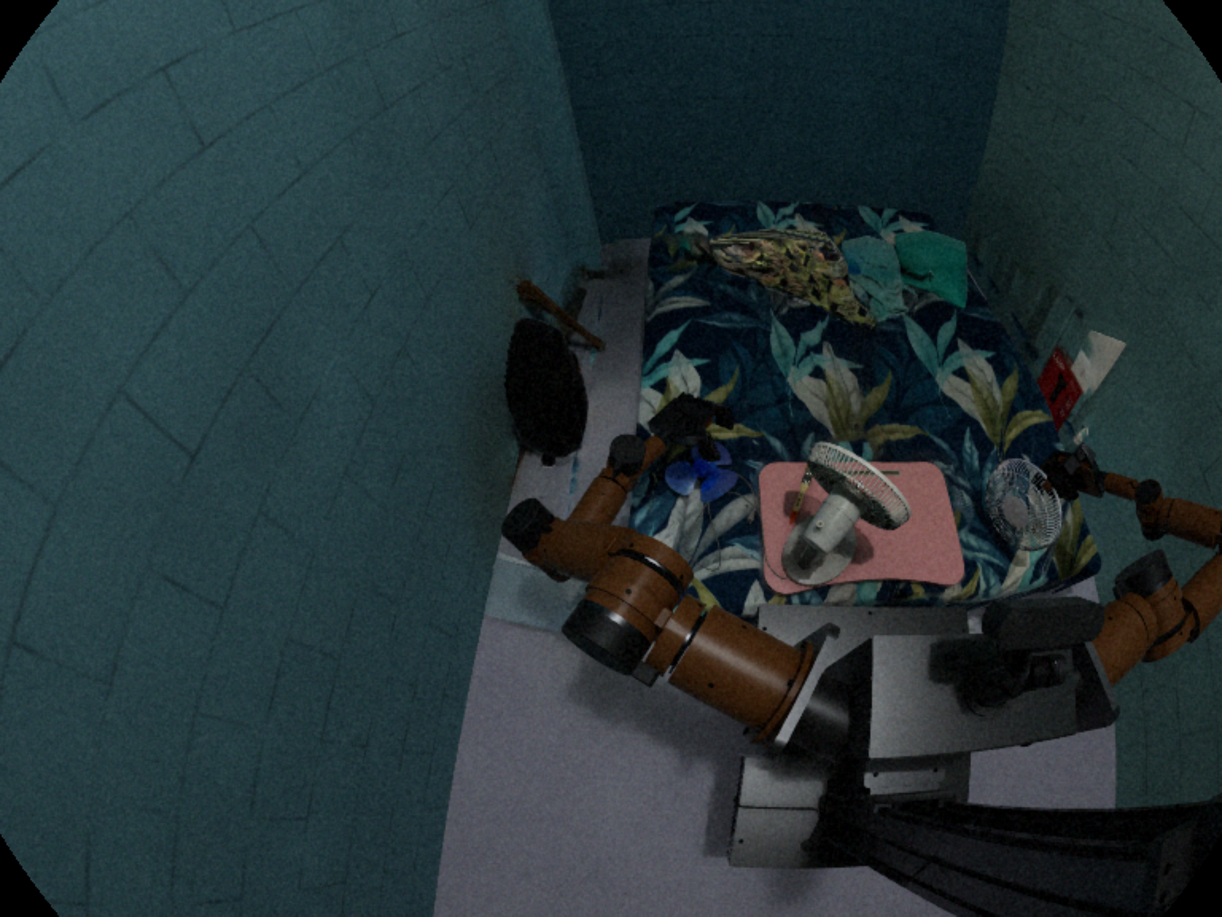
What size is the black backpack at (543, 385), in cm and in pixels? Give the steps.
True span: about 51.7 cm
Endpoints: (529, 318), (559, 456)
Span in the image = sqrt((559 - 529)^2 + (456 - 318)^2) = 141 px
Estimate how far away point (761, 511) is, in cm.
131.0
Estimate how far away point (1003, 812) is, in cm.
37.3
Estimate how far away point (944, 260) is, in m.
1.642
